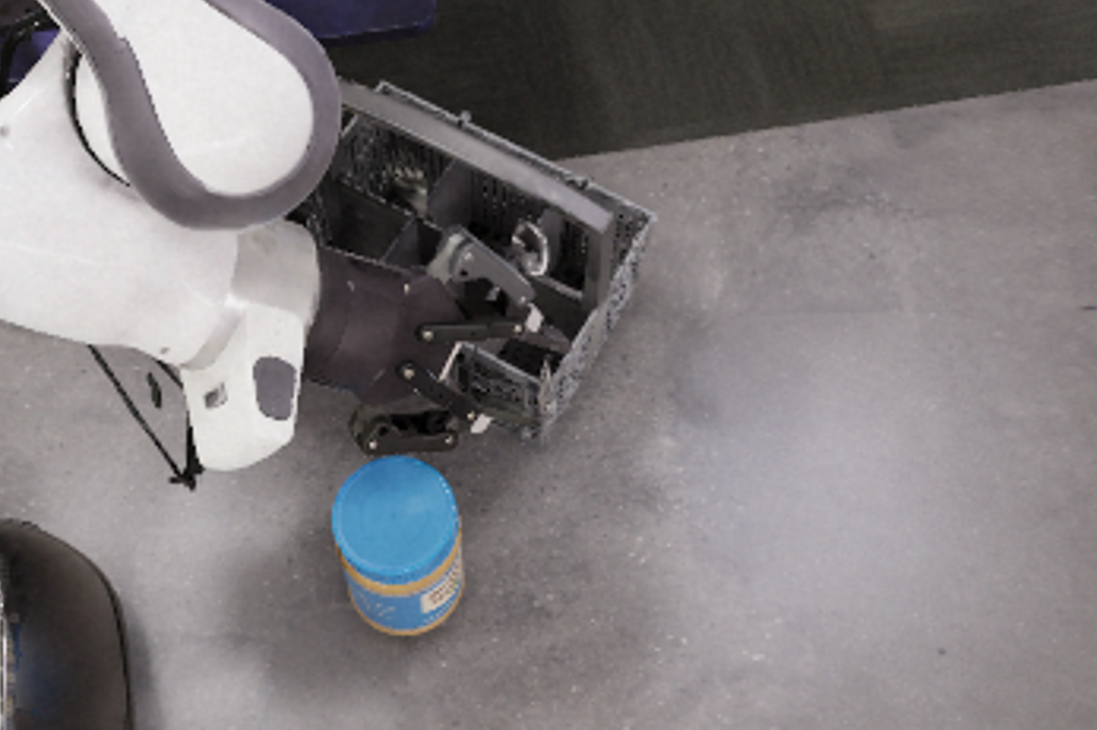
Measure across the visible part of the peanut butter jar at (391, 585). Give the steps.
Physical size ≈ 7.0 cm
Edge pixels: (351, 594), (464, 571)
Size in the image = √((464 - 351)² + (594 - 571)²) = 115 px
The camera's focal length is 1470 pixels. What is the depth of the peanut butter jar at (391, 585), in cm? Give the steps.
Distance = focal length · physical size / size in the image = 1470 · 7.0 / 115 = 89.5 cm
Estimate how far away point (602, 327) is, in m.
0.997
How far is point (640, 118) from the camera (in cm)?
232.5
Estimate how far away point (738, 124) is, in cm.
232.8
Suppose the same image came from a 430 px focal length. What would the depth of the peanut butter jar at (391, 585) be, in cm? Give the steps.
Distance = focal length · physical size / size in the image = 430 · 7.0 / 115 = 26.2 cm
